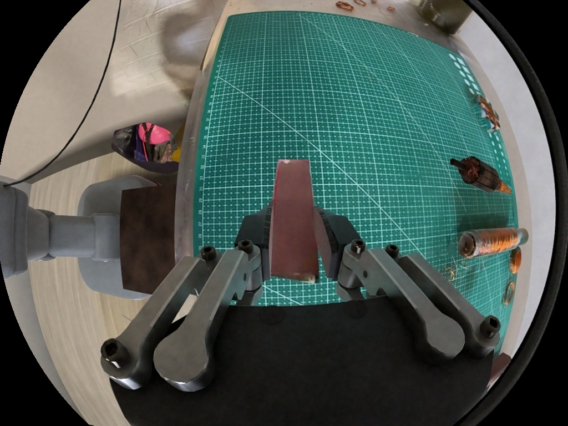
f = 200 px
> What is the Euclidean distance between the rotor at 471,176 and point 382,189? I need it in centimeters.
11.4
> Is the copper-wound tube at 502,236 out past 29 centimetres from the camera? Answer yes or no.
no
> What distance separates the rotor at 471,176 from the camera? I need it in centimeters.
13.9
